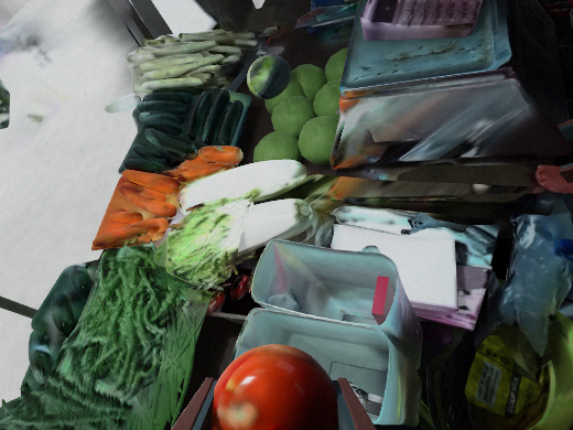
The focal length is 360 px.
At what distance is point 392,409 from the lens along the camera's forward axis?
1.059 ft

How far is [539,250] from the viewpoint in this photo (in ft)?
1.65

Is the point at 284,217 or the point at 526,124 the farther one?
the point at 284,217

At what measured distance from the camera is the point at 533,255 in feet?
1.66

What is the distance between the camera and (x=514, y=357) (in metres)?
0.55

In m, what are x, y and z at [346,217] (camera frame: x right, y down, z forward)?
(0.103, 0.005, 0.617)

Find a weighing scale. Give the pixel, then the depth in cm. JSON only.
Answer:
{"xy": [381, 125], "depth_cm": 52.3}

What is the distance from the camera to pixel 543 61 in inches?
20.42

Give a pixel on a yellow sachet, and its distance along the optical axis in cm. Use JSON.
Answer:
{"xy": [504, 386], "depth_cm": 51.1}

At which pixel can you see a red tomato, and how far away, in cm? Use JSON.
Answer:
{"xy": [255, 404], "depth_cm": 14.3}

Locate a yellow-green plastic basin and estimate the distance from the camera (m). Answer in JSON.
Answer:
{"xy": [570, 337], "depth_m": 0.502}

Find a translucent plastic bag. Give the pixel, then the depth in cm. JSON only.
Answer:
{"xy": [540, 286], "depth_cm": 50.5}

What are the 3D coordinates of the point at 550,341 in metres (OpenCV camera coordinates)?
(0.397, 0.190, 0.540)

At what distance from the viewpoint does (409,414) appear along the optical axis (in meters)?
0.38

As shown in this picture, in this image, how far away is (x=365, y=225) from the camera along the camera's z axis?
1.981 ft

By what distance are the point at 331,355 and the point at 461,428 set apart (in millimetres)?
192

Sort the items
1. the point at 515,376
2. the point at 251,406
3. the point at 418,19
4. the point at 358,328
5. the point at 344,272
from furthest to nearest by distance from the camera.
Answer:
the point at 515,376
the point at 418,19
the point at 344,272
the point at 358,328
the point at 251,406

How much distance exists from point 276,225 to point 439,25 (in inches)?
13.92

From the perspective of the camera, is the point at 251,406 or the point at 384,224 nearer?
the point at 251,406

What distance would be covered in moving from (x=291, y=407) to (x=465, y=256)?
1.587 ft

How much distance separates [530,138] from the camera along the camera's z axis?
0.48 m

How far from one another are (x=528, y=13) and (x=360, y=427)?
0.65 metres
